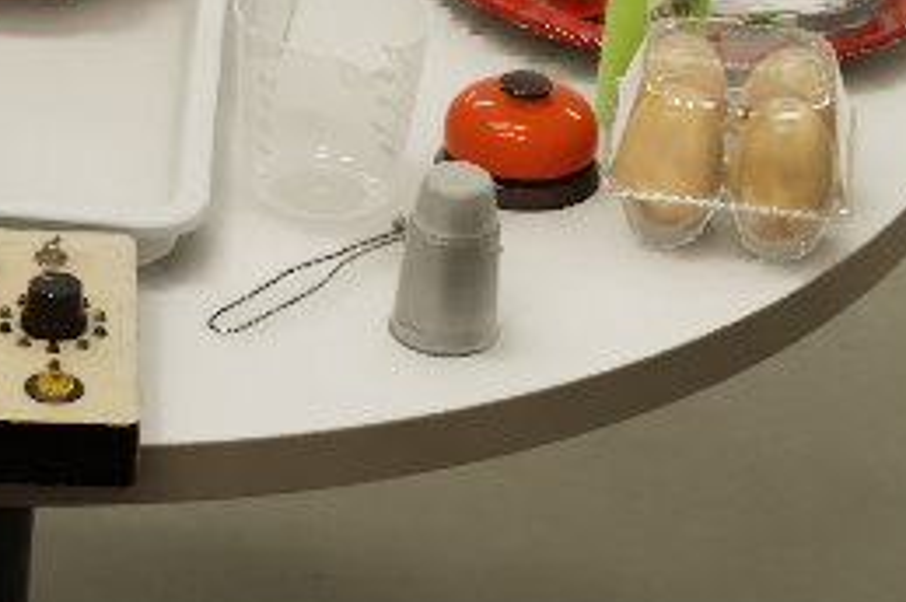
(1) Grasp planning: width of the eggs?
Options: 0.8 feet | 0.3 feet
Solution: 0.3 feet
(2) How far is the eggs from me, looking through this camera?
Options: 15.7 feet | 8.0 feet | 30.9 feet
Solution: 8.0 feet
(3) Depth to the grey container located at (459,208), please.
Options: 7.7 feet | 16.2 feet
Solution: 7.7 feet
